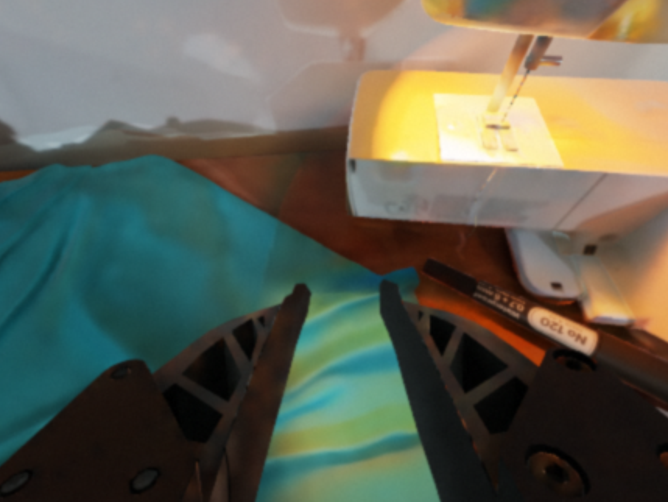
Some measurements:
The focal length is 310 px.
Tell me how far into the scene the black cylinder at column 463, row 284 sits, measured from the camera.
Roughly 20.7 cm from the viewpoint.
hey which is further back, the point at column 87, row 337 or the black marker at column 648, row 374
That would be the point at column 87, row 337.
distance camera the point at column 405, row 292
Roughly 21.3 cm from the viewpoint.
What distance is there between the black marker at column 648, row 374 and the point at column 87, row 337?
That's roughly 32.2 cm.
whats closer to the camera the point at column 562, row 198 or the point at column 418, row 357
The point at column 418, row 357, I think.
How far does the point at column 131, row 311 lie from the point of view of this shot?
The camera is 21.2 cm from the point at column 131, row 311.
need distance the black cylinder at column 463, row 284 to the point at column 35, row 323
Roughly 28.1 cm in a straight line.
what depth is the point at column 35, row 323 at
Roughly 21.0 cm.
